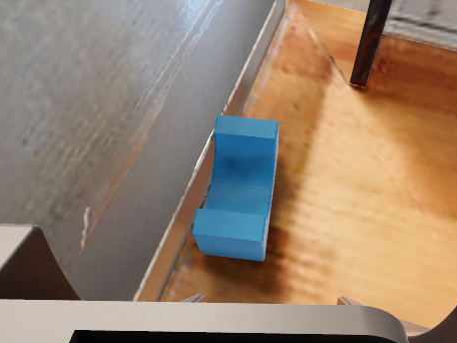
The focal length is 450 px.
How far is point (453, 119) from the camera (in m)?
0.254
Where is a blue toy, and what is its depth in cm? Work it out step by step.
Pixel: (243, 222)
Opposite edges: (226, 256), (244, 117)
Size in the image = √((244 - 226)² + (256 - 117)²) = 140 px
Real size ≈ 6.4 cm
Distance = focal length × real size / size in the image = 450 × 6.4 / 140 = 20.6 cm
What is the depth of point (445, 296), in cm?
20.3
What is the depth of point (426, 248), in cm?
21.5
